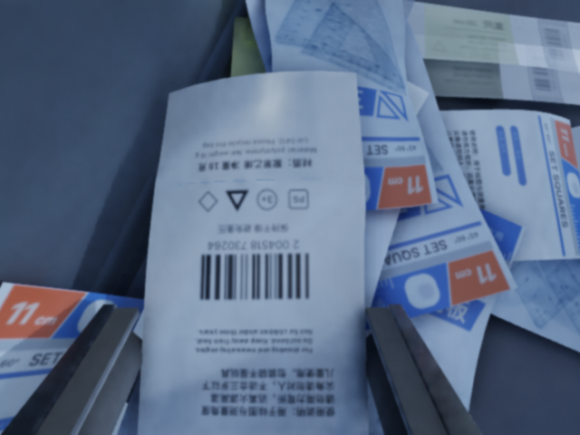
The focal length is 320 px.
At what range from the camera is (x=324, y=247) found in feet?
0.36

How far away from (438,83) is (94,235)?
19.6 centimetres

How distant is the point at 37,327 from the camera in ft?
0.33

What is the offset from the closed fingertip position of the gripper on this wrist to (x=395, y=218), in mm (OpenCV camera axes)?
(57, -32, 16)

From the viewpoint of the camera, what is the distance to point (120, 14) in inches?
3.76

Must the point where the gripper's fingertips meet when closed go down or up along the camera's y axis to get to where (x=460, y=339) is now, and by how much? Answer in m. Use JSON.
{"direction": "down", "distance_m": 0.022}

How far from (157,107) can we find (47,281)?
0.09 metres

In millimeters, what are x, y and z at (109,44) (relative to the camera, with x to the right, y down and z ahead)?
(-55, -53, 96)

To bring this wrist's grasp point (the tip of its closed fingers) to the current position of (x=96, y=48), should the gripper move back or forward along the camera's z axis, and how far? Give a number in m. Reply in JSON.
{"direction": "back", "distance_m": 0.030}

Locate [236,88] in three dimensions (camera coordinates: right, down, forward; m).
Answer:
(-0.020, -0.049, 0.121)

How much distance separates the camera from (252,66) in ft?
0.58

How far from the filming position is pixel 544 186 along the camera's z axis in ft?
0.55

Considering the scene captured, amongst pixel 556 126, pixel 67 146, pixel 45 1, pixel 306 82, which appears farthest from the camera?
pixel 556 126

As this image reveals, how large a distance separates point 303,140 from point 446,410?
86 mm

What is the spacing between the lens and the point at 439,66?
0.19 meters

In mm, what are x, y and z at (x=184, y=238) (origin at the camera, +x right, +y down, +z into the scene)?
(-37, 7, 111)

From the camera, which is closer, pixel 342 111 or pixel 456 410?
pixel 456 410

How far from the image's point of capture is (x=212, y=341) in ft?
0.35

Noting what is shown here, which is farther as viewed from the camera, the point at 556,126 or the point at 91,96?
the point at 556,126

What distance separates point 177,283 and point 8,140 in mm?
61

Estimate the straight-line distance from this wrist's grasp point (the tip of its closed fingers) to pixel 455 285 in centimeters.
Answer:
8.5

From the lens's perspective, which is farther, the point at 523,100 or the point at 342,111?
the point at 523,100

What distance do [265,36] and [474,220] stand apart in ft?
0.42

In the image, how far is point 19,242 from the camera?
0.309ft

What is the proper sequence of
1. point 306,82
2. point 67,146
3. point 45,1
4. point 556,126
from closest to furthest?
1. point 45,1
2. point 67,146
3. point 306,82
4. point 556,126

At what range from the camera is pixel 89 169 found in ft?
0.37

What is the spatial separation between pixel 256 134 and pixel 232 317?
0.06m
